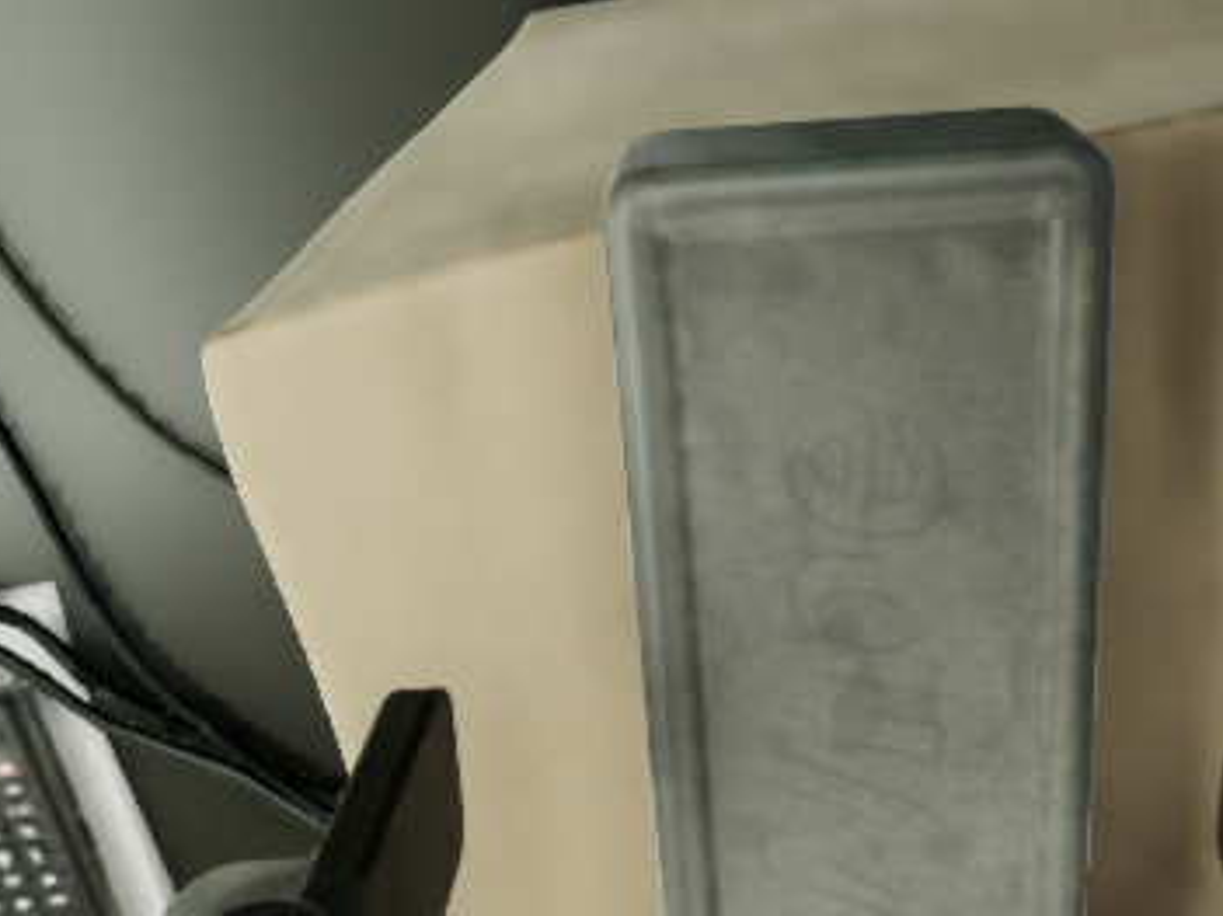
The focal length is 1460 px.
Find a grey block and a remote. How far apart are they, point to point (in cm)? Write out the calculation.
Grey block: at (862, 280), depth: about 15.0 cm
Remote: at (19, 844), depth: about 51.2 cm
Offset in the image plane: about 32.1 cm
Depth offset = 51.2 - 15.0 = 36.2 cm
Total distance = sqrt(offset in the image plane^2 + depth offset^2) = sqrt(32.1^2 + 36.2^2) = 48.4 cm
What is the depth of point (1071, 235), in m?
0.148
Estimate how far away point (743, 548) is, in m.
0.161
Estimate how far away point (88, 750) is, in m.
0.519
